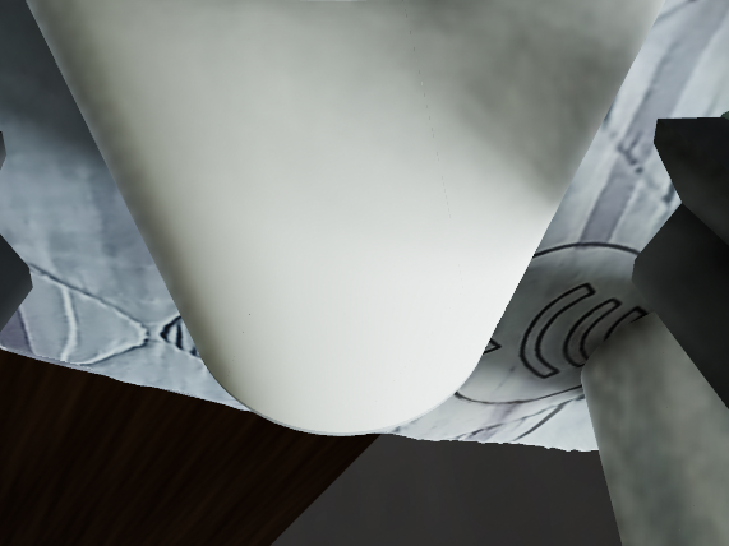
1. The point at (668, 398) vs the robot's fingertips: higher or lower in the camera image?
lower
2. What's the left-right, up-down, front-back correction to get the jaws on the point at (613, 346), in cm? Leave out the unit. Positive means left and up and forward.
(-6.9, -6.5, +5.4)
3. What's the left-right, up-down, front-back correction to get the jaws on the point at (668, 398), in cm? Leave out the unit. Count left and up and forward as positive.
(-7.3, -6.5, +3.4)
